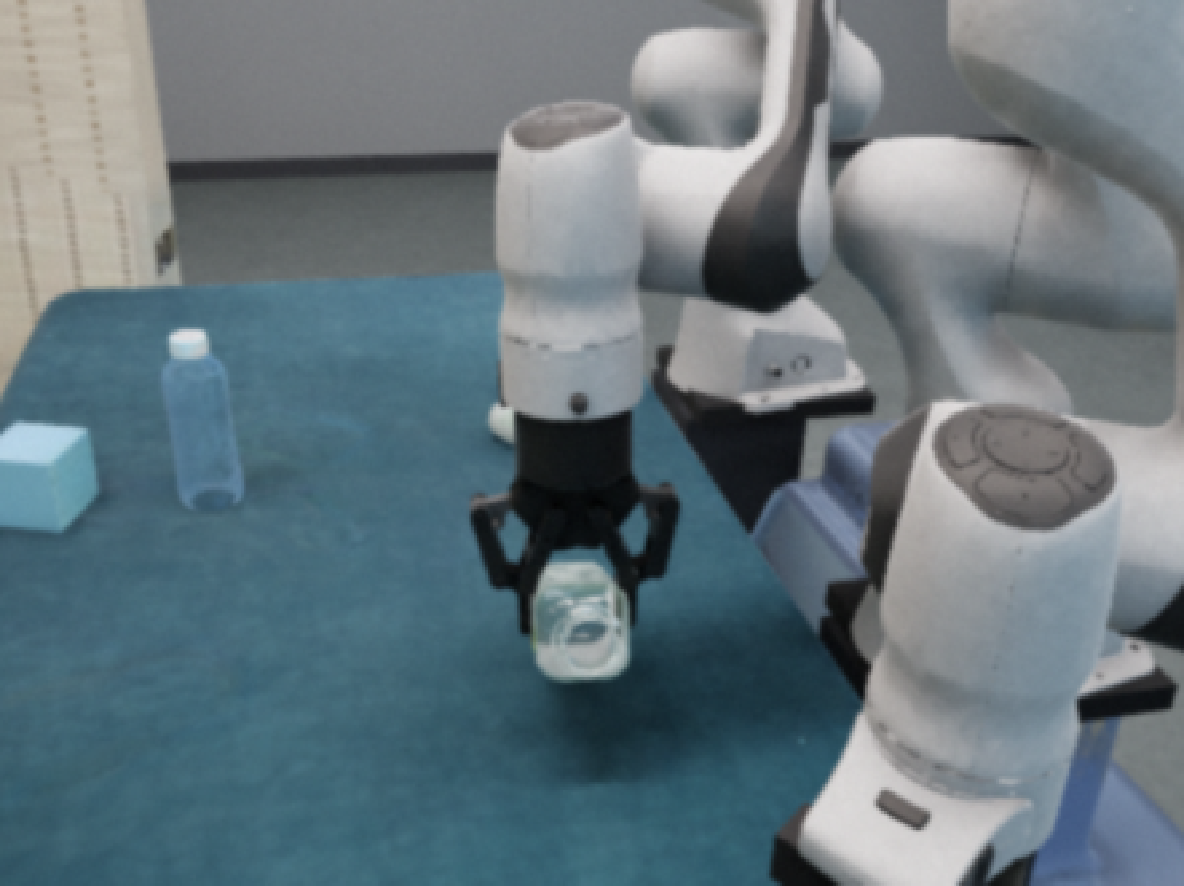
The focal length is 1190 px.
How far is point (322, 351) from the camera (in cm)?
142.5
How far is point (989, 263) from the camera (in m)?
0.752
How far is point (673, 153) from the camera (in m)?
0.750
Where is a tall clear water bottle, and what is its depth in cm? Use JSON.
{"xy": [199, 432], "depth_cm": 104.6}
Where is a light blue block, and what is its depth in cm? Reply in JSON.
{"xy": [9, 469], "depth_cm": 102.3}
